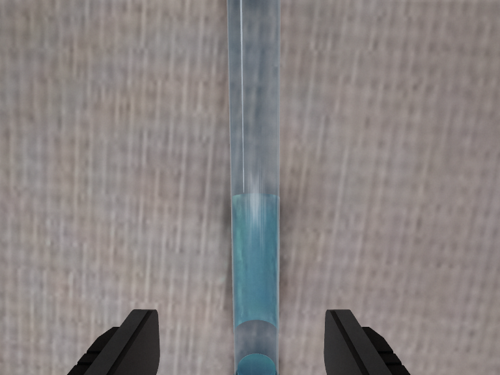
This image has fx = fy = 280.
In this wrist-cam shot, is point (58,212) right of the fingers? No.
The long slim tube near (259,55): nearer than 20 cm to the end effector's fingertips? Yes.
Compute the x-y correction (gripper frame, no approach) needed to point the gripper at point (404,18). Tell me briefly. Go 9.1 cm right and 13.5 cm up.
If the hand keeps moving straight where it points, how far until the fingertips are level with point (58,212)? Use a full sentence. In the gripper's forward direction, the gap from the tips to point (58,212) measures 9.2 cm.
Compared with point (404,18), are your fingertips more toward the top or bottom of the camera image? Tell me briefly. The fingertips are closer to the bottom edge than point (404,18).
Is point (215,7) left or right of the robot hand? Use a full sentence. For alignment with point (215,7), the direction of travel is left.
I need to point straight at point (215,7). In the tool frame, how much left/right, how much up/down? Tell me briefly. Move the gripper 1.7 cm left and 14.0 cm up.
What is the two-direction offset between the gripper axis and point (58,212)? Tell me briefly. It's 11.7 cm left and 2.1 cm up.
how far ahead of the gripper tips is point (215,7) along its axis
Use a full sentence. To be level with point (215,7), the gripper must still advance 9.1 cm.
